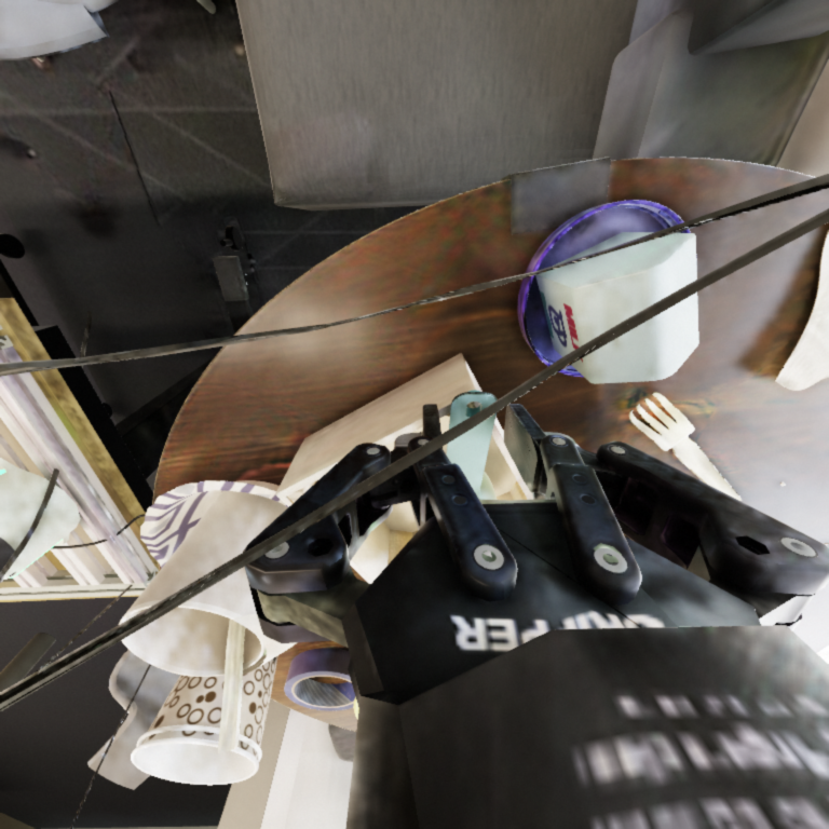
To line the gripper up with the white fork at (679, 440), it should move 167 mm right and 47 mm down.
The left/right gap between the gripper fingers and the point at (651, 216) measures 101 mm right.
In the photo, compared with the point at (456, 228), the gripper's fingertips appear lower.
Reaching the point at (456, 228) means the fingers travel 5 mm left, 90 mm up and 59 mm forward.
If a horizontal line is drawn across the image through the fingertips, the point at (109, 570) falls below it.
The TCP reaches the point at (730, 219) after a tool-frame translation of 147 mm right, 94 mm up and 61 mm forward.
